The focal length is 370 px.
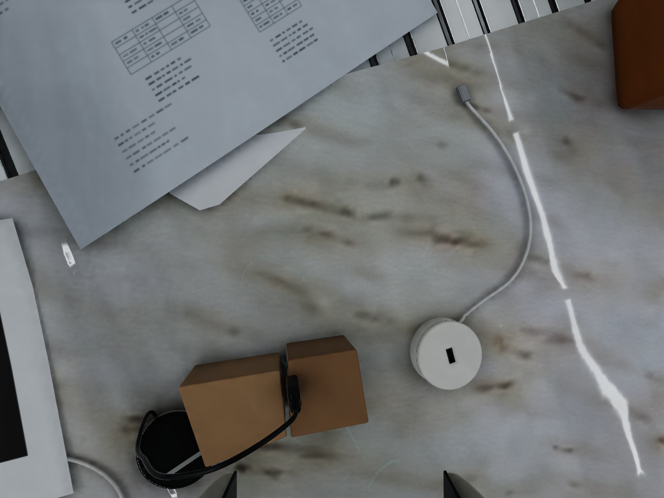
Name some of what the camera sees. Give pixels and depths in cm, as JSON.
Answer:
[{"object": "white round docking station", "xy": [438, 357], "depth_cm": 31.7}, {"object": "light-brown block", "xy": [321, 367], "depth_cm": 27.0}]

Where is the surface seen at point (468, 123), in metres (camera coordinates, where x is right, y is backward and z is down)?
(0.130, -0.351, -0.120)

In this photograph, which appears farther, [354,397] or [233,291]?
[233,291]

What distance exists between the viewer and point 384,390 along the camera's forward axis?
33.3cm

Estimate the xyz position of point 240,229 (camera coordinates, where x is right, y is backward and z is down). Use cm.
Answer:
(-7.8, -31.6, -1.7)

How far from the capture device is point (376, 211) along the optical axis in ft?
1.099

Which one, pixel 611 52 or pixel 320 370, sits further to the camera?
pixel 611 52

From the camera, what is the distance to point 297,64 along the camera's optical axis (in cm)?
31.6

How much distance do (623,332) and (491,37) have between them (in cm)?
32.3

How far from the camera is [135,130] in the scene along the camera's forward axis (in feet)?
0.947

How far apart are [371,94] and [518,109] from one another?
0.484 ft

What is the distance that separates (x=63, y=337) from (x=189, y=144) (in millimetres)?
185

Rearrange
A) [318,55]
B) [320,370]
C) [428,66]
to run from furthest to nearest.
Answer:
[428,66]
[318,55]
[320,370]

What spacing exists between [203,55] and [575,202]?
371 millimetres

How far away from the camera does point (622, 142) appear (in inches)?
14.75

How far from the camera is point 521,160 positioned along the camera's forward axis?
358 mm

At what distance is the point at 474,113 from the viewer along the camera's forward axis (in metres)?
0.347

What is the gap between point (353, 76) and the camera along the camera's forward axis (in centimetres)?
32.8
